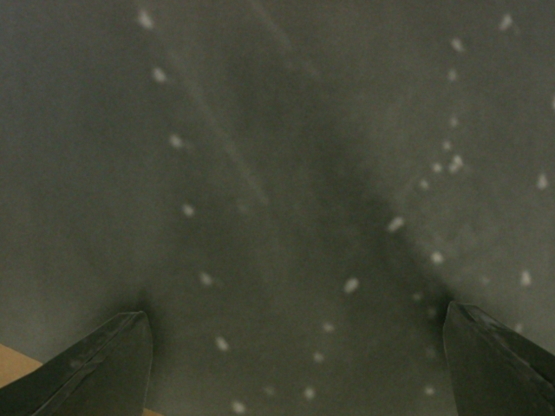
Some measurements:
Input: Please estimate how far the surface at (x=193, y=393) lies from the surface at (x=175, y=106).
[A] 10.9 cm
[B] 18.6 cm
[C] 6.3 cm
[D] 3.7 cm
Output: C
Input: What distance separates the surface at (x=275, y=272) from the camera?
[A] 15.2 cm
[B] 27.6 cm
Output: A
Input: What depth does the camera see the surface at (x=176, y=300) at?
[A] 51.7 cm
[B] 15.4 cm
[C] 34.5 cm
[D] 23.0 cm
Output: B
Input: More than 10 cm between the camera and the surface at (x=414, y=81)?
[A] Yes
[B] No
Output: A
Input: Estimate the distance between the camera and the surface at (x=193, y=393).
[A] 15.8 cm
[B] 3.6 cm
[C] 33.0 cm
[D] 7.6 cm
Output: A
Input: How far does the surface at (x=388, y=159) lie from the point of view of this shot?
[A] 9.2 cm
[B] 14.6 cm
Output: B
Input: Distance from camera to the surface at (x=175, y=106): does it exceed 6 cm?
[A] No
[B] Yes
Output: B
Input: The surface at (x=102, y=238) is how far from the camera?
[A] 8.4 cm
[B] 48.4 cm
[C] 15.1 cm
[D] 27.0 cm
Output: C
